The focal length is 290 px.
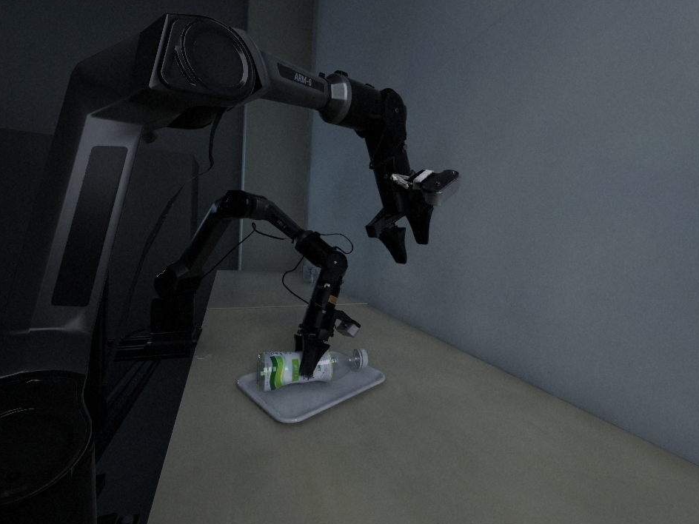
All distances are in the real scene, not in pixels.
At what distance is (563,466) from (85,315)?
1.895 ft

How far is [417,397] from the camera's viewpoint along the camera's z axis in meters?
0.57

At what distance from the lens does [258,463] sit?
0.39m

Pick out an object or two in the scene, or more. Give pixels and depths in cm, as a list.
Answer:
- clear bottle (335, 359): 59.3 cm

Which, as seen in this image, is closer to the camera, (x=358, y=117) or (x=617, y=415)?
(x=358, y=117)

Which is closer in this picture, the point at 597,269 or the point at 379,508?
the point at 379,508

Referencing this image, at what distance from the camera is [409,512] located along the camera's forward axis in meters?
0.33

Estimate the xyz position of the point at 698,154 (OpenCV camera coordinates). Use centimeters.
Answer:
(51.5, -16.0, 42.3)

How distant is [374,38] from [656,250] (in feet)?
4.87

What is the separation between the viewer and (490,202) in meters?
0.76

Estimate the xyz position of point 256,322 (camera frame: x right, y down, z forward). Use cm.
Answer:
(-31.9, 20.6, 102.5)

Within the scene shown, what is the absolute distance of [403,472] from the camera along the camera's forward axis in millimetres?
387

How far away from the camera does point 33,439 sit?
6.89 inches

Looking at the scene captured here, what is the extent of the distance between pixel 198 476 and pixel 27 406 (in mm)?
263

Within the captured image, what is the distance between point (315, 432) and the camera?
0.46 m

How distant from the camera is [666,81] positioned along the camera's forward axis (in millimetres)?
454

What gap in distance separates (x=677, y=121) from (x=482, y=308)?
1.664 feet
